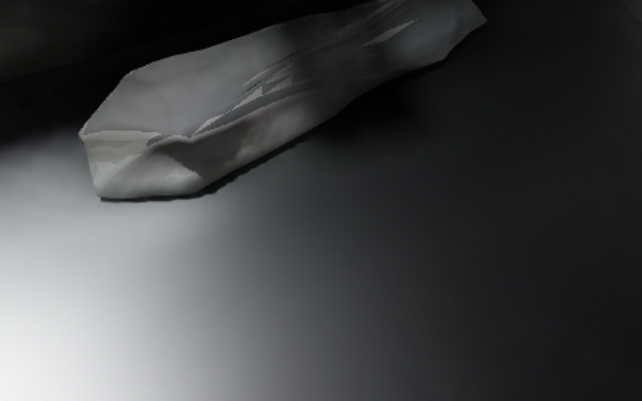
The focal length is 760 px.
Does the crumpled grey scrap at (183,117) fall at a range of less than 7.1 cm from the camera?
A) Yes B) No
B

What's the distance from my viewpoint to point (61,276)?
A) 13 cm B) 18 cm
A

Check whether point (10,342) lies at a greater depth than point (173,17).
A) No B) Yes
A

Camera-to-point (101,309) range?
A) 12 cm B) 3 cm C) 6 cm D) 25 cm
A

For this image, determine the depth of point (557,143).
A) 43 cm B) 26 cm C) 15 cm
C

Distance of point (231,243) from the lens?
A) 13 cm B) 4 cm C) 7 cm D) 2 cm
A

From where this photo was taken, how far away is point (146,338)?
A) 7 cm B) 12 cm
B

I'm wondering how far the crumpled grey scrap at (183,117) is from point (61,276).
A) 2 cm B) 3 cm
B

